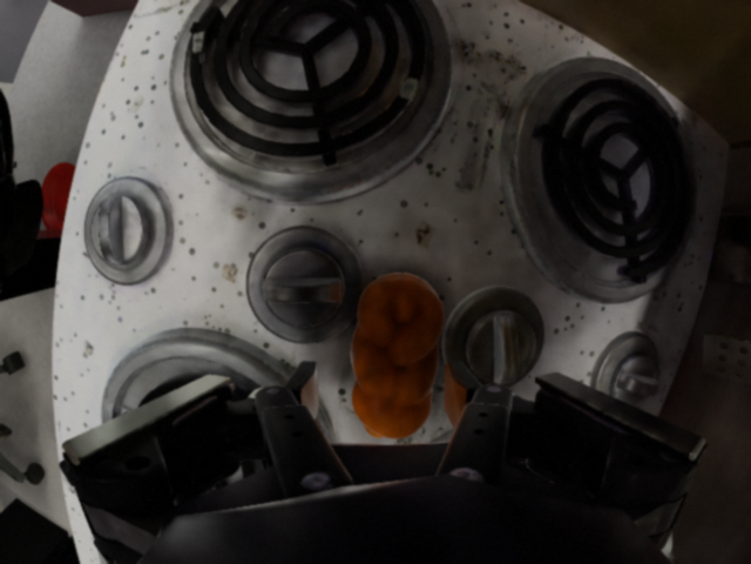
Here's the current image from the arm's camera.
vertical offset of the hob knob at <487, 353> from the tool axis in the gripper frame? 8 millimetres up
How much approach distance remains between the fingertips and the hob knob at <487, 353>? around 9 millimetres
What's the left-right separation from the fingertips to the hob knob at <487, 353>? 49 millimetres right
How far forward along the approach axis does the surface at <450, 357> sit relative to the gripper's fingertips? around 16 millimetres
